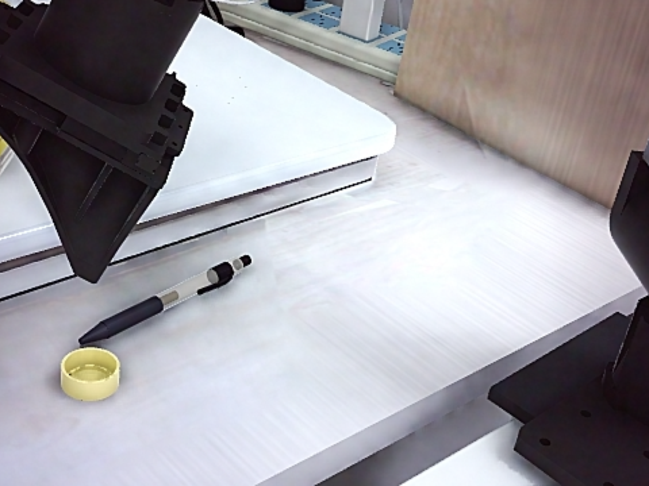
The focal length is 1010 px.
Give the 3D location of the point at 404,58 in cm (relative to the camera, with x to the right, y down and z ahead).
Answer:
(7.6, -17.4, 95.5)

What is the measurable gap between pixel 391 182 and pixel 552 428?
12.41 inches

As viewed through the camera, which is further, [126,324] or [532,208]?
[532,208]

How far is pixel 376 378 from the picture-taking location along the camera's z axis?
59.3 centimetres

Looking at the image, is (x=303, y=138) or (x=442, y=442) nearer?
(x=303, y=138)

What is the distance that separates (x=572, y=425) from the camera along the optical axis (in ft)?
1.812

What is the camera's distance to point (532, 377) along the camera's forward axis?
23.40 inches

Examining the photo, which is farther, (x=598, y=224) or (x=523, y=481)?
(x=598, y=224)

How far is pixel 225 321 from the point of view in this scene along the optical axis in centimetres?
62.0

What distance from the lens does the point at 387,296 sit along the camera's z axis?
2.202 feet

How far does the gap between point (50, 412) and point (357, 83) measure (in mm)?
556

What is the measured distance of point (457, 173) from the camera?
2.789ft

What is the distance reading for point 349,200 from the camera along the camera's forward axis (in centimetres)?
78.0

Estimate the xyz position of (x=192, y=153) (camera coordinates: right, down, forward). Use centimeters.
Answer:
(-9.0, -6.2, 69.2)

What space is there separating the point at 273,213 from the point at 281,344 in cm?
16.0

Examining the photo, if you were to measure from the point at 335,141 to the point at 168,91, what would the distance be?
11.14 inches

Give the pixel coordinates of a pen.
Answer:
(223, 277)

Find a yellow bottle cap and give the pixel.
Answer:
[100,373]

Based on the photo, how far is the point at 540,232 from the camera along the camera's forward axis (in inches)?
30.71
